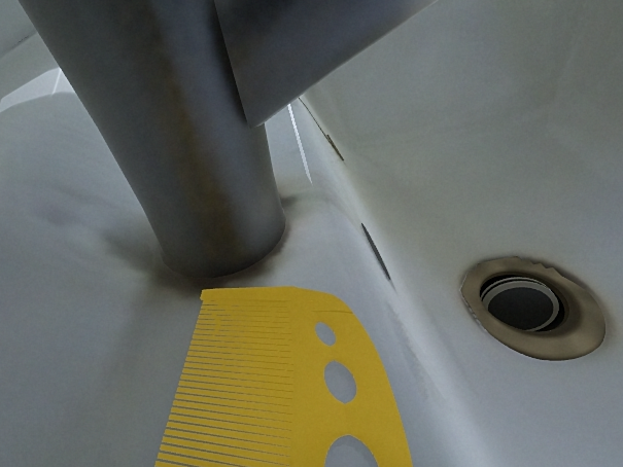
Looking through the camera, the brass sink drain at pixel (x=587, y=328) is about 8.3 inches away.
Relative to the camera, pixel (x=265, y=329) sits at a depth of 3.4 inches.
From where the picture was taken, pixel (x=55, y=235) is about 3.3 inches away.
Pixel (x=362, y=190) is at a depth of 10.3 inches.
